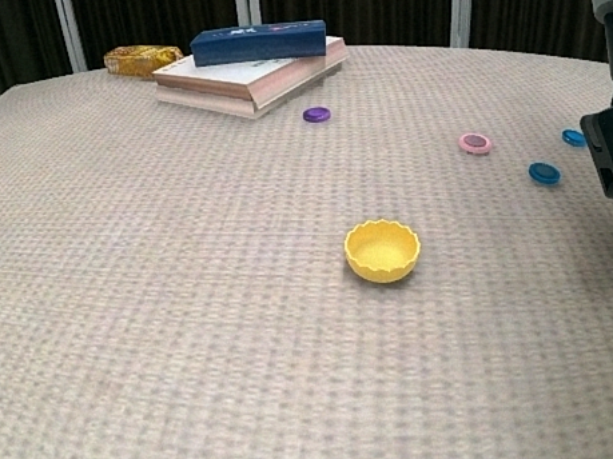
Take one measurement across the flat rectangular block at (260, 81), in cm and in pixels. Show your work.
True span: about 23.2 cm
Edge pixels: (157, 95), (331, 72)
Span in pixels = sqrt((331 - 157)^2 + (95 - 72)^2) = 176 px
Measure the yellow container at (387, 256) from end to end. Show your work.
True span: about 4.7 cm
Edge pixels: (344, 250), (419, 250)
Span in pixels = 419 - 344 = 75 px
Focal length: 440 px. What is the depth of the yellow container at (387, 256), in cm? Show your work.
Depth = focal length * true span / span in pixels = 440 * 4.7 / 75 = 27.6 cm
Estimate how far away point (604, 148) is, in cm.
22.0
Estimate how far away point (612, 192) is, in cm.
23.1
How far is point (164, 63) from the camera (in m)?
0.604
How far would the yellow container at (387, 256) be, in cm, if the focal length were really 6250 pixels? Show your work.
Depth = focal length * true span / span in pixels = 6250 * 4.7 / 75 = 391.7 cm
